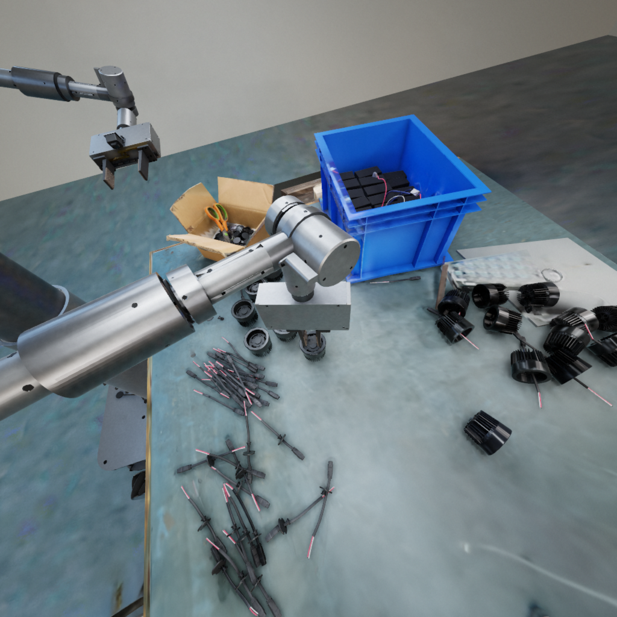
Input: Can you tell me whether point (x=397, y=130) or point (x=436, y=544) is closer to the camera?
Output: point (x=436, y=544)
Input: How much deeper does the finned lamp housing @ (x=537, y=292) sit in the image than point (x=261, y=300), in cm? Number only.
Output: 17.4
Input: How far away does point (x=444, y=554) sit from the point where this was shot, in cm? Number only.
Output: 39.6
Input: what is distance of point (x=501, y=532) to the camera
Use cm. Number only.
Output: 40.3
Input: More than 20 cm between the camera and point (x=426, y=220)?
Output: Yes
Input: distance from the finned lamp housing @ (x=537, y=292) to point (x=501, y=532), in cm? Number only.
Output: 47.6
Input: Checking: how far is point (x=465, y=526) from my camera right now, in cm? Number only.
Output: 41.1
